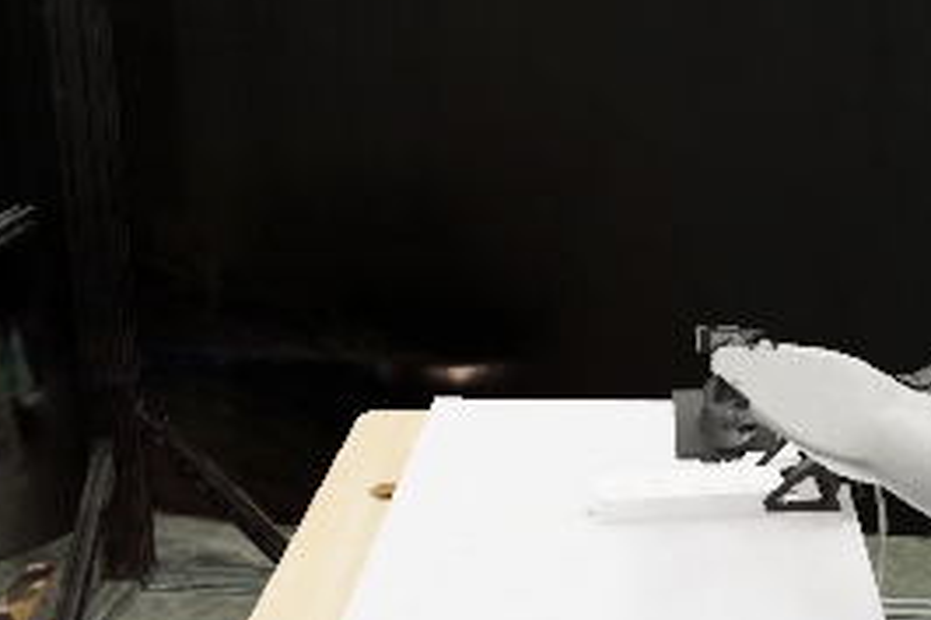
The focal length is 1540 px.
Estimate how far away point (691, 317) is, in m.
3.029
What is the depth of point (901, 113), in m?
2.876
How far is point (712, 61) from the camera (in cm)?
290.6
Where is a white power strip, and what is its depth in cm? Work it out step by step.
Location: (708, 502)
Opposite edges: (591, 501), (769, 490)
Apparent size = sqrt((769 - 591)^2 + (501 - 490)^2) = 178 px
True size: about 18.9 cm
Distance = focal length * true size / apparent size = 1540 * 18.9 / 178 = 163.5 cm
